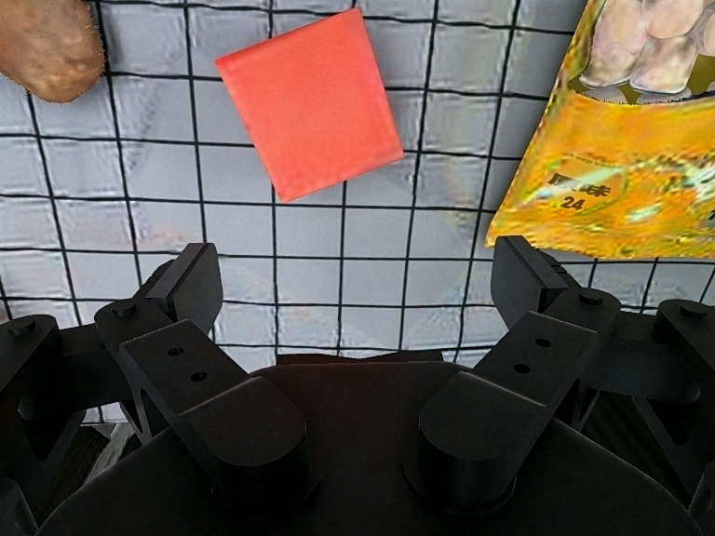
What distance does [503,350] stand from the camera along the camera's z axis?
0.255 feet

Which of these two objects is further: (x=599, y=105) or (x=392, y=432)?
(x=599, y=105)

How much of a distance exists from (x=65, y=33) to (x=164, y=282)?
0.194 metres

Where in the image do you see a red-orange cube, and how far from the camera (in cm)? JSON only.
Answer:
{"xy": [302, 120], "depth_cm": 22.9}

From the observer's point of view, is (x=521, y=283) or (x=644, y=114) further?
(x=644, y=114)

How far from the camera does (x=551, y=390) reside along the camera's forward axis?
0.069 meters

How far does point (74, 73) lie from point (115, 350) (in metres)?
0.221

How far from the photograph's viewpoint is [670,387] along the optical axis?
9.9 centimetres

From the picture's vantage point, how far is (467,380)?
2.65 inches

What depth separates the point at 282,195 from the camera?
24.4 centimetres

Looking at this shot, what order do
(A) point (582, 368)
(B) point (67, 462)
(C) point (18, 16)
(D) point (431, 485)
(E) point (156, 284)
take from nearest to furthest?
(D) point (431, 485) → (A) point (582, 368) → (E) point (156, 284) → (C) point (18, 16) → (B) point (67, 462)

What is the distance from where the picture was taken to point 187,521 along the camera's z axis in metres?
0.057

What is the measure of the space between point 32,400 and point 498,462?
9.3cm

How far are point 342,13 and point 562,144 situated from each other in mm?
152

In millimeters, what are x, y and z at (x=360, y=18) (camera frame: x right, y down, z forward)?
(1, -112, 211)

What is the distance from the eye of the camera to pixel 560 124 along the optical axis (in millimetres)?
276

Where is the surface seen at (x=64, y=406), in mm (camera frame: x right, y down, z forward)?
(-62, 29, 100)

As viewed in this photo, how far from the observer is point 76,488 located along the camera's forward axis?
3.056 feet
